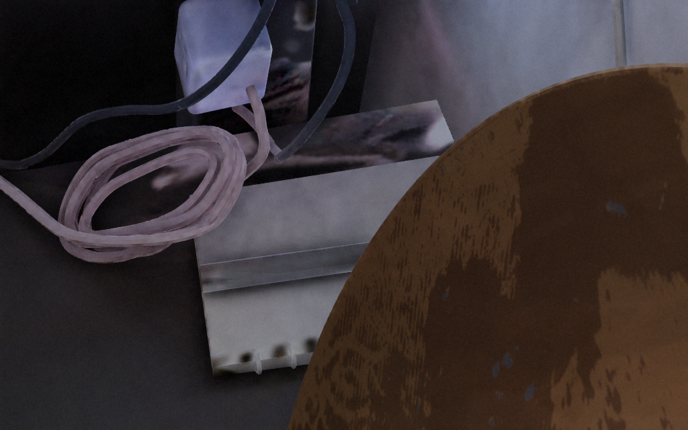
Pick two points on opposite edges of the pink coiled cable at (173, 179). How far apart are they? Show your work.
Real size ~ 8.6 cm
Endpoints: (44, 226), (270, 145)
Apparent size = sqrt((270 - 44)**2 + (226 - 145)**2) = 240 px
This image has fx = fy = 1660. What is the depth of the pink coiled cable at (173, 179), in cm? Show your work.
Distance from the camera = focal length * real size / apparent size = 1660 * 8.6 / 240 = 59.5 cm
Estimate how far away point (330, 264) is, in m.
0.60
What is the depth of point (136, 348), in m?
0.59
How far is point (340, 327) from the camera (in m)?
0.48
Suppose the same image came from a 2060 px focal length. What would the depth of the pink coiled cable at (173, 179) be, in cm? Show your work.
Distance from the camera = focal length * real size / apparent size = 2060 * 8.6 / 240 = 73.8 cm
